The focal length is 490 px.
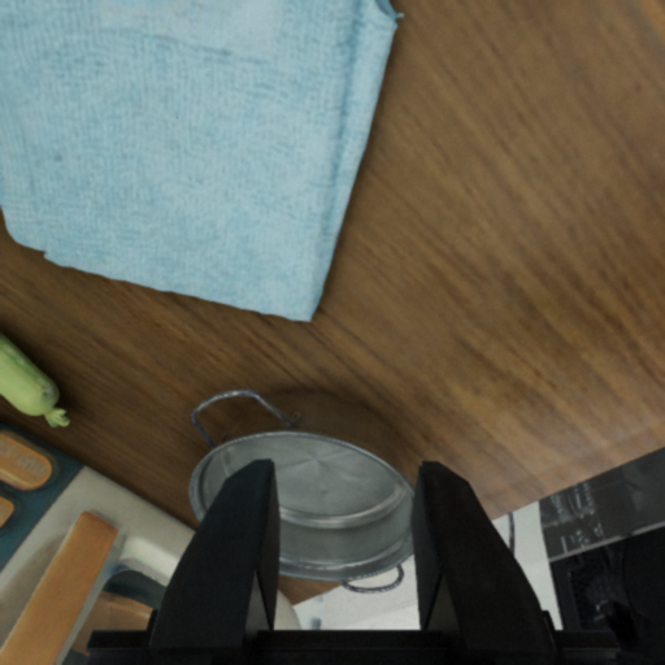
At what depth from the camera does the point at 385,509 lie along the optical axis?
242mm

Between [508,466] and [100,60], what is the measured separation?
217 mm

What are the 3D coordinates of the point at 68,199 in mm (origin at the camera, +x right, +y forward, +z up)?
(-90, 168, 45)

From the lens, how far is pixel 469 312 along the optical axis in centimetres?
17.9

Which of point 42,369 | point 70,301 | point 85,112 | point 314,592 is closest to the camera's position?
point 85,112

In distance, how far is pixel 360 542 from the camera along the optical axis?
240 mm

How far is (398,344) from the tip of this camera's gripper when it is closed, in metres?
0.075

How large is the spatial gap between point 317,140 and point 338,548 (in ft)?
0.624

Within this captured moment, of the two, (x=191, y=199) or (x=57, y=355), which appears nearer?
(x=191, y=199)

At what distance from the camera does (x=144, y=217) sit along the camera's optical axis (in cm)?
16.7

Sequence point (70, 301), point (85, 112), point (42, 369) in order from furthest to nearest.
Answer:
1. point (42, 369)
2. point (70, 301)
3. point (85, 112)

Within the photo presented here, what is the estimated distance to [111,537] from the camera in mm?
236

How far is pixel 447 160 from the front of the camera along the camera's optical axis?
150mm

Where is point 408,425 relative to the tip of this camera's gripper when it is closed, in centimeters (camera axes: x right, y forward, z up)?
(3.0, 8.5, 0.1)

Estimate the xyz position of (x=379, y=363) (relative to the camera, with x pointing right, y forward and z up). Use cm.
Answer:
(1.9, 19.8, -1.2)

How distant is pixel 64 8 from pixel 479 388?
0.608 feet

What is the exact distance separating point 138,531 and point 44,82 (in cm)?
21.1

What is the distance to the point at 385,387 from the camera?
20.5cm

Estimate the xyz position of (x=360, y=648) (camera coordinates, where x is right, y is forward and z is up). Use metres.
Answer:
(0.005, 0.093, -0.060)

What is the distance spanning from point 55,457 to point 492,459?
0.709 feet

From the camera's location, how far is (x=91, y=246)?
0.177 metres

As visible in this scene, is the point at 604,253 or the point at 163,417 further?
the point at 163,417

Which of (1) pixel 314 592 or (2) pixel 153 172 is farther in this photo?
(1) pixel 314 592

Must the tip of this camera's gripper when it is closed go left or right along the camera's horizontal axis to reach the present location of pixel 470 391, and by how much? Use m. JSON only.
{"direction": "right", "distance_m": 0.053}

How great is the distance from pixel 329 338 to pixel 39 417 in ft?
0.519

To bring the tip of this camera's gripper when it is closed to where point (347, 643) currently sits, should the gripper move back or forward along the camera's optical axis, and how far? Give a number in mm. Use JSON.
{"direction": "back", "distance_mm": 36}

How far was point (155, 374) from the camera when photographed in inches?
8.56
